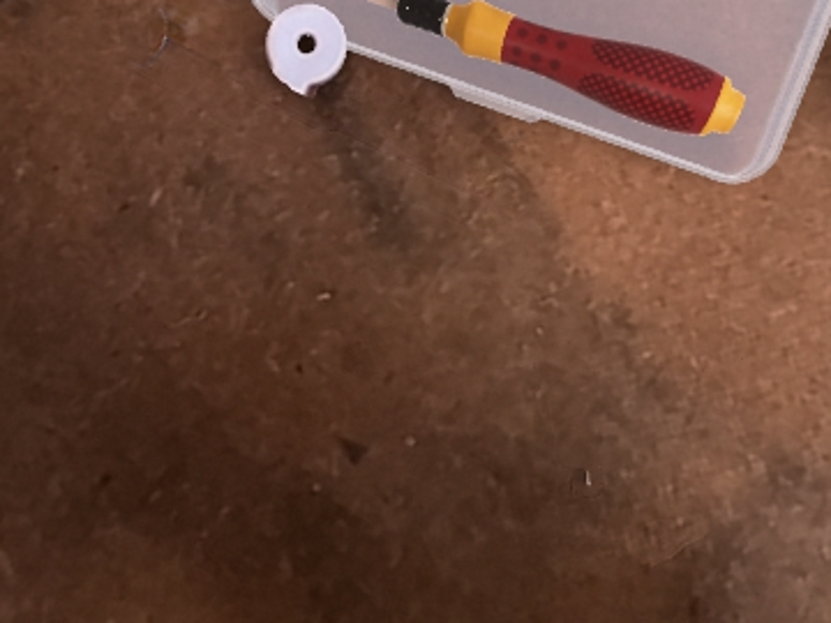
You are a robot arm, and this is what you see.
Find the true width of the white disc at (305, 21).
25 millimetres
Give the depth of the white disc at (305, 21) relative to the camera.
163 millimetres
